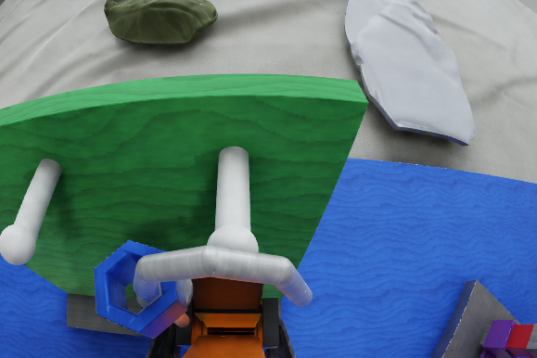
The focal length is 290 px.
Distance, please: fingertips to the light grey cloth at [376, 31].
39.4 cm
